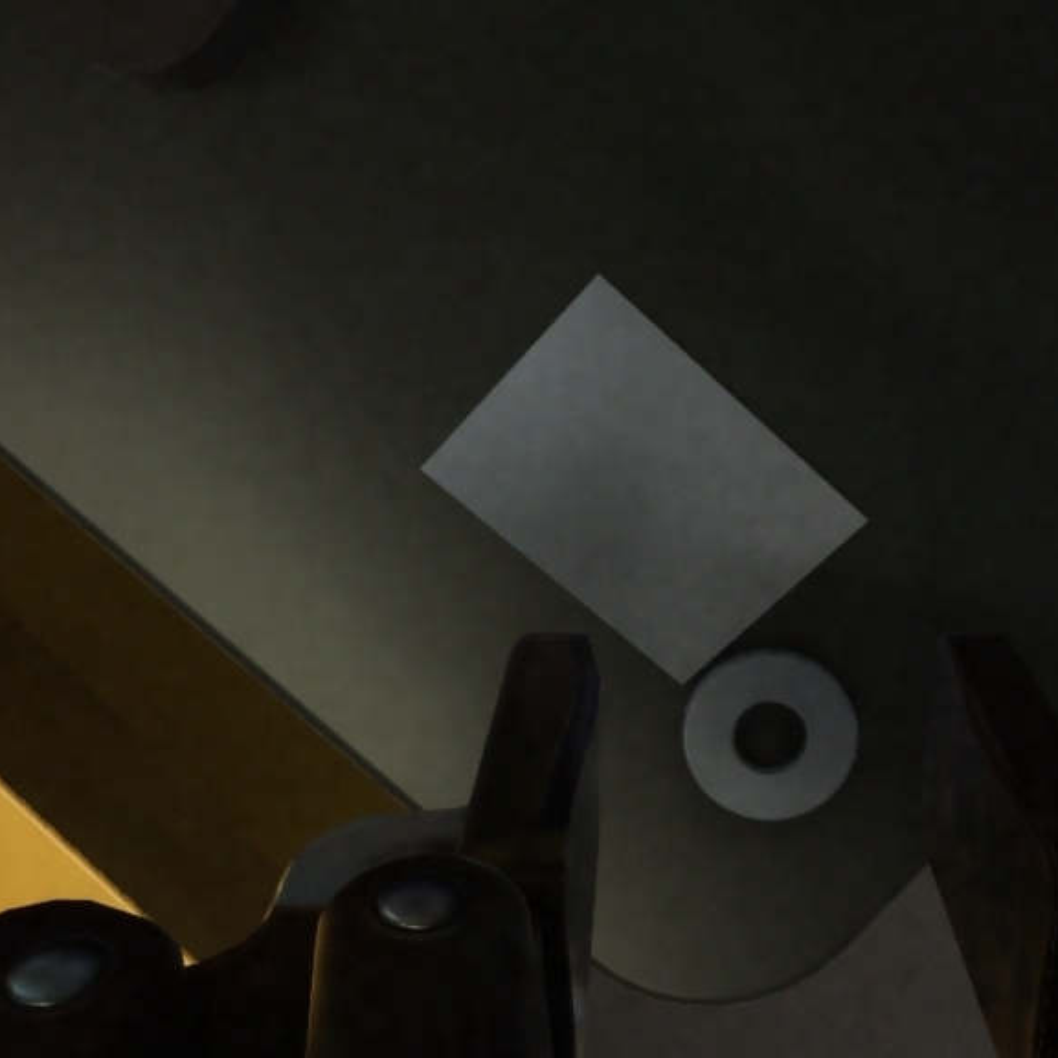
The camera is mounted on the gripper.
would the washer be more than 4 cm across
No
